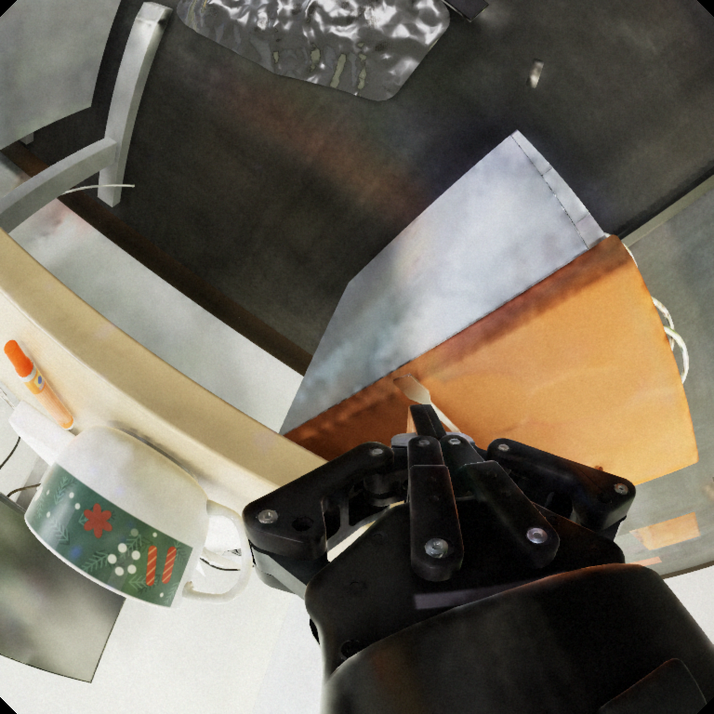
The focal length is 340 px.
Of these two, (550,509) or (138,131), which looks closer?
(550,509)

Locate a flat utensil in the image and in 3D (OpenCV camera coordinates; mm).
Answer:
(411,386), at (51, 28, 316)

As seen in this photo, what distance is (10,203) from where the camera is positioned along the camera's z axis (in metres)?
0.429

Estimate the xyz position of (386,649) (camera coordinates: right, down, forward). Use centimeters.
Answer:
(0.4, 4.1, 3.5)

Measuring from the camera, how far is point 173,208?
0.886m

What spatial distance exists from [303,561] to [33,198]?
985mm

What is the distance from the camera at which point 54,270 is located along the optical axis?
75.4 centimetres

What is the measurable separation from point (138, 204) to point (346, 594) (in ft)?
4.088

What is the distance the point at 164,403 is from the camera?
145 millimetres

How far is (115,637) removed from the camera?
479 mm

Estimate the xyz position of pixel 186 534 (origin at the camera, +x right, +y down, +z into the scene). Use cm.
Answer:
(-9.8, 10.1, 15.9)

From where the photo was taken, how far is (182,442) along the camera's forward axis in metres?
0.151

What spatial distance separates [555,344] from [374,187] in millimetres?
627

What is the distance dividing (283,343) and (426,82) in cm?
92.6

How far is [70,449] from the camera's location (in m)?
0.144

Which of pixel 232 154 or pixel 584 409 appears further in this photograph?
pixel 232 154

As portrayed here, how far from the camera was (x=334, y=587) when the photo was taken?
0.204ft

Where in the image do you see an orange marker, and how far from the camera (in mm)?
(33,383), 165 mm

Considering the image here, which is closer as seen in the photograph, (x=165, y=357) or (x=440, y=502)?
(x=440, y=502)
